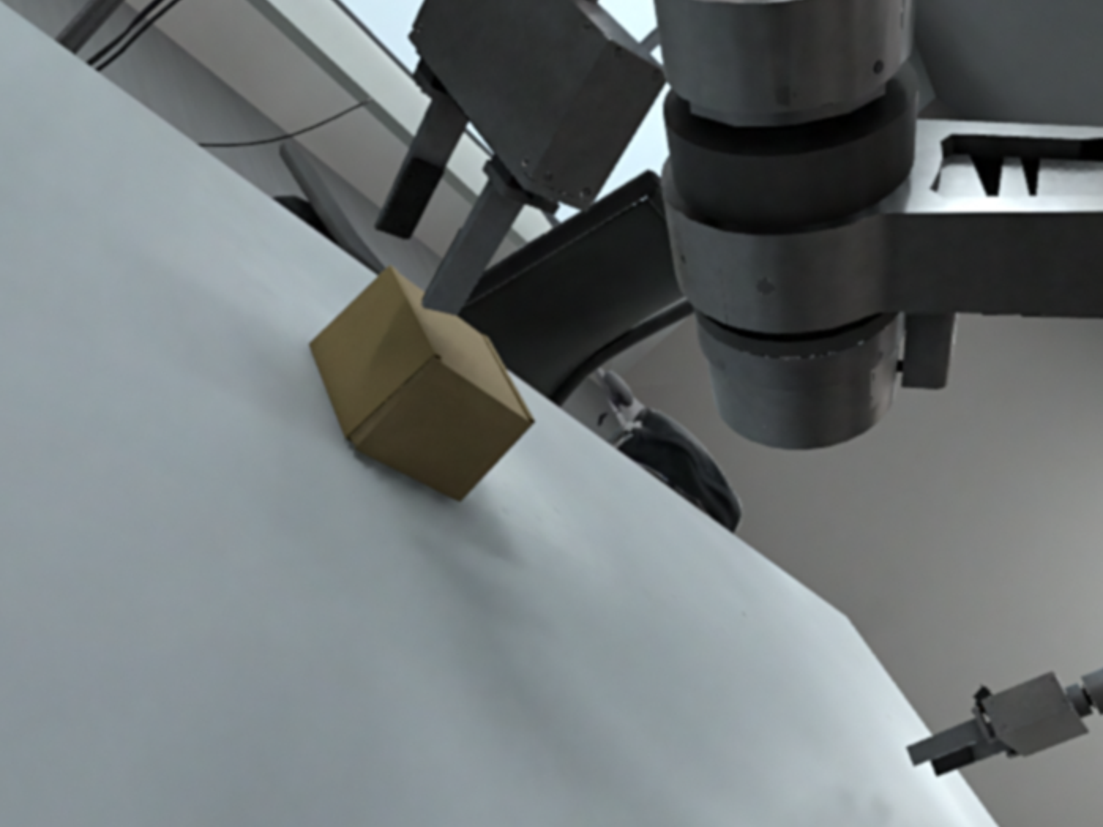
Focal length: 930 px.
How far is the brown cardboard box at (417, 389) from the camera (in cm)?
62.7
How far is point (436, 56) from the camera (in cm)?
52.8
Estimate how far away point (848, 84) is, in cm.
22.4
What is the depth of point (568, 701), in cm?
59.9
